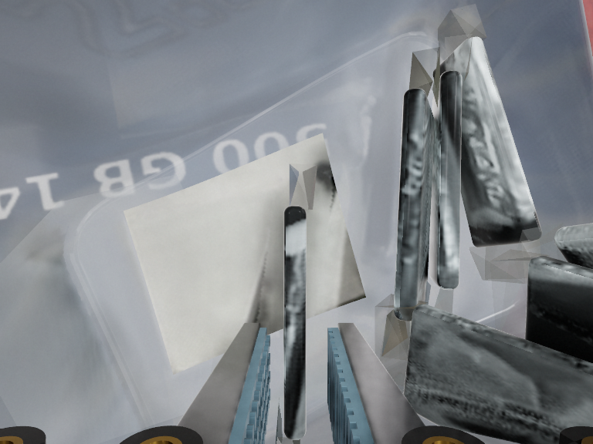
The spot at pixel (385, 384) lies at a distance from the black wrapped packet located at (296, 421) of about 49 millimetres.
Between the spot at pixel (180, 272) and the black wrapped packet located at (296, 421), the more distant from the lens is the spot at pixel (180, 272).
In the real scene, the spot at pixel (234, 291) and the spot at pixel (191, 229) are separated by 26 millimetres, point to point.
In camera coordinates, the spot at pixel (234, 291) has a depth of 145 millimetres.
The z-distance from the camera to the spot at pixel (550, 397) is 93 millimetres.
